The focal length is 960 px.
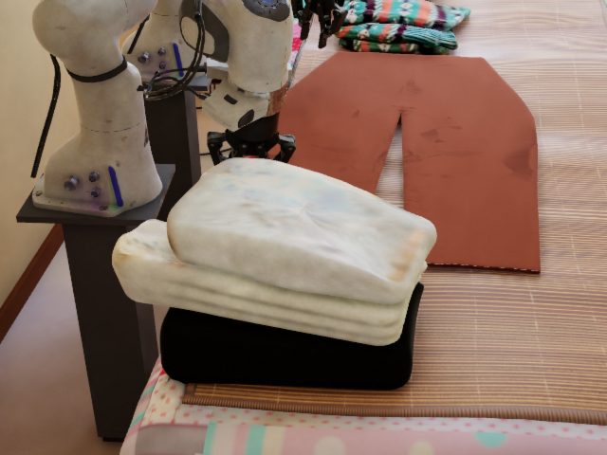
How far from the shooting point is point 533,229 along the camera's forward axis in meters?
1.566

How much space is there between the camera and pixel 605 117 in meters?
1.968

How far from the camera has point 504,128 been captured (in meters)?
1.888

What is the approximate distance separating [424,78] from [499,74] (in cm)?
17.7

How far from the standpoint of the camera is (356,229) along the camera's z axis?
1272 mm

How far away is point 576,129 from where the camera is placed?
1936 mm

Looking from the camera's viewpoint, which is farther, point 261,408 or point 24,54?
point 24,54

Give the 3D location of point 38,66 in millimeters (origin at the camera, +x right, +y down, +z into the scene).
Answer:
(-663, -402, 2403)

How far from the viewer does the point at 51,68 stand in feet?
8.172

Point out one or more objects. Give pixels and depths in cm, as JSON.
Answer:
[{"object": "folded white sweatshirt", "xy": [353, 224], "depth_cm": 128.2}]

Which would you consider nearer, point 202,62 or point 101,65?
point 101,65

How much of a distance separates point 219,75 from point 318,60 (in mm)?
772

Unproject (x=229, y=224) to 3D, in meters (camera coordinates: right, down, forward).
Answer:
(-0.095, -0.004, 1.228)

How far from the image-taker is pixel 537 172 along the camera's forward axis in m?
1.738

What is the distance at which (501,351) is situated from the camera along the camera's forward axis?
1.304 meters

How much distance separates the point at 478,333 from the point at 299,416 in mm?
296

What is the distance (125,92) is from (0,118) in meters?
0.760

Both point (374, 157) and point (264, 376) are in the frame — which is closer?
point (264, 376)
